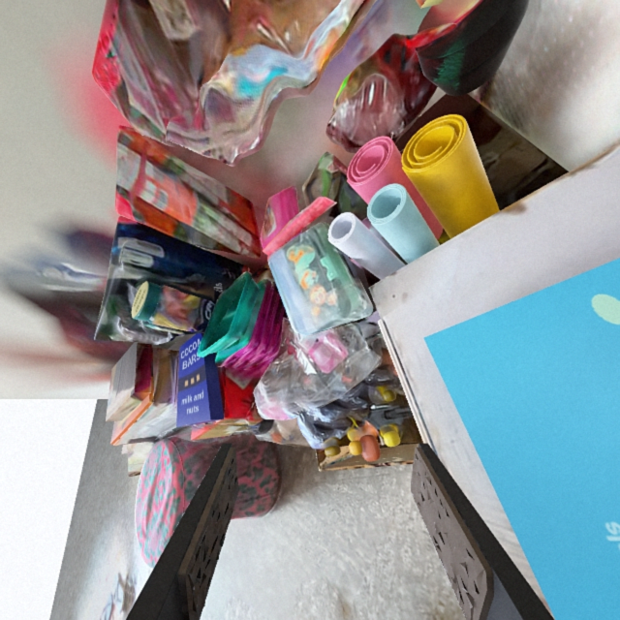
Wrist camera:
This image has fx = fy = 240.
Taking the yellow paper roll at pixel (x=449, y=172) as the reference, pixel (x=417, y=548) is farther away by 35 cm.
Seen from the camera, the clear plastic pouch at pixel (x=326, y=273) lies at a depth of 34 cm.
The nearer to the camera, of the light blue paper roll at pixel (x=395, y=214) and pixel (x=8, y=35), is the light blue paper roll at pixel (x=395, y=214).
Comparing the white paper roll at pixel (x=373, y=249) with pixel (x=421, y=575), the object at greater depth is pixel (x=421, y=575).
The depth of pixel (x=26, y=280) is 64 cm.
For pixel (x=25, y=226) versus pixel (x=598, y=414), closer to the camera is pixel (x=598, y=414).
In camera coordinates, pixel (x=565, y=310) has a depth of 16 cm.
